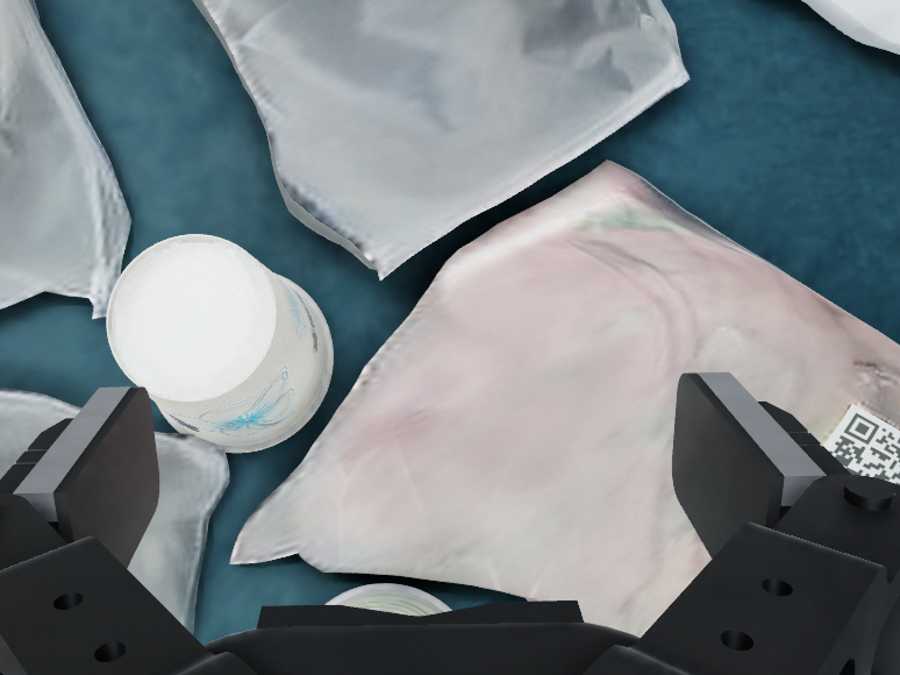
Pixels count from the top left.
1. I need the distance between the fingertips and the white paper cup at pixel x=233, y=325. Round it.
The gap is 14 centimetres.
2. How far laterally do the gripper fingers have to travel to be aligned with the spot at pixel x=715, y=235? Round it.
Roughly 12 centimetres to the right for the spot at pixel x=715, y=235.
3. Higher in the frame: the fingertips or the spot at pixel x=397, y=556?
The fingertips are higher in the frame.
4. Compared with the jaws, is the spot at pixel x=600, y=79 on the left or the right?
Pretty sure it's right.
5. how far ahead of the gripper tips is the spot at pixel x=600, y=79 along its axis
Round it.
It's 21 centimetres.
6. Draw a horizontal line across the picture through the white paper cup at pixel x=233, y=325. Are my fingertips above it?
No.
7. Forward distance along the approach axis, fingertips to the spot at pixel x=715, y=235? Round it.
The spot at pixel x=715, y=235 is 20 centimetres ahead.
